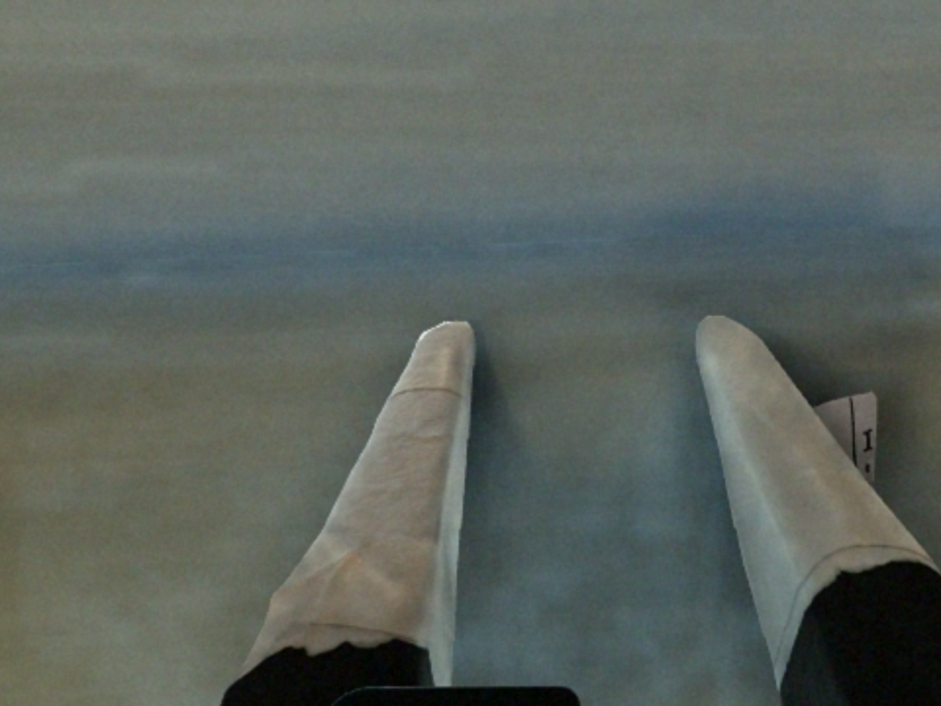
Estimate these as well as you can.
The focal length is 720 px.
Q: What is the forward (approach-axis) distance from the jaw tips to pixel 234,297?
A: approx. 1.8 centimetres
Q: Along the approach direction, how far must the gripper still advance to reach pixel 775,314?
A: approx. 0.9 centimetres
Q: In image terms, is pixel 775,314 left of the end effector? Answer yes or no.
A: no
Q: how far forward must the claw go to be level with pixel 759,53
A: approx. 9.6 centimetres
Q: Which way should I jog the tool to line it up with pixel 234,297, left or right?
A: left
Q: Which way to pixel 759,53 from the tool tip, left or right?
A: right
